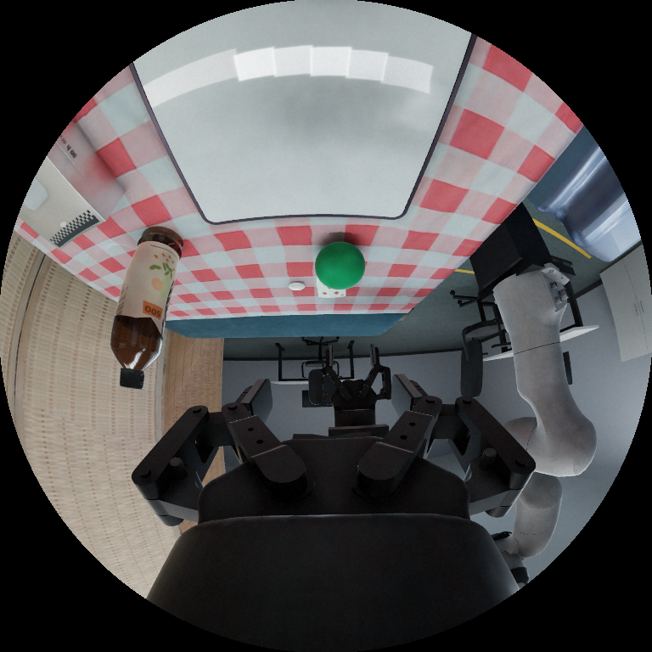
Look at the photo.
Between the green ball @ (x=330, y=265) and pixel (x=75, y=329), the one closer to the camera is the green ball @ (x=330, y=265).
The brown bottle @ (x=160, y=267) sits 197 millimetres from the camera.
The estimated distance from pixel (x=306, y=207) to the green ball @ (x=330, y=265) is 71 millimetres.
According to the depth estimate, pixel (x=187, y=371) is 746 millimetres from the camera.
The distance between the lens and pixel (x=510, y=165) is 124 millimetres.
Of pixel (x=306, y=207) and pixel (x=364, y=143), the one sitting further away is pixel (x=306, y=207).
